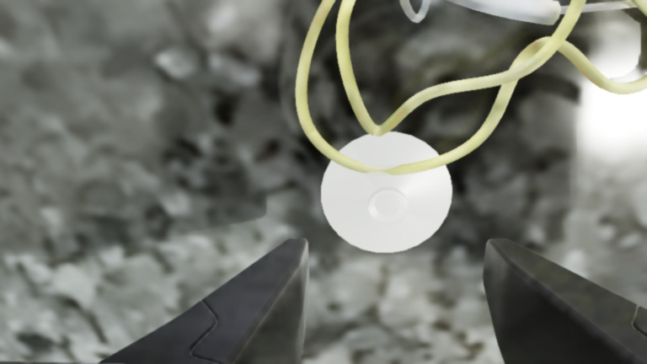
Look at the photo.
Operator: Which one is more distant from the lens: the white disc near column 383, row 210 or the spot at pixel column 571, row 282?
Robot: the white disc near column 383, row 210
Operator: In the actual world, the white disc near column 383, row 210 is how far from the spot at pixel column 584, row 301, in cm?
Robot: approx. 5.2 cm
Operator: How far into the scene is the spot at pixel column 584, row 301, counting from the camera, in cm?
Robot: approx. 7.5 cm
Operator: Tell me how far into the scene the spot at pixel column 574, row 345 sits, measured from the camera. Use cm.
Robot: approx. 7.2 cm
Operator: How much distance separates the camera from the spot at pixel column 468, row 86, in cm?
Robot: approx. 10.5 cm
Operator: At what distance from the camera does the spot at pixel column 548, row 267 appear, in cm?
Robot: approx. 8.9 cm
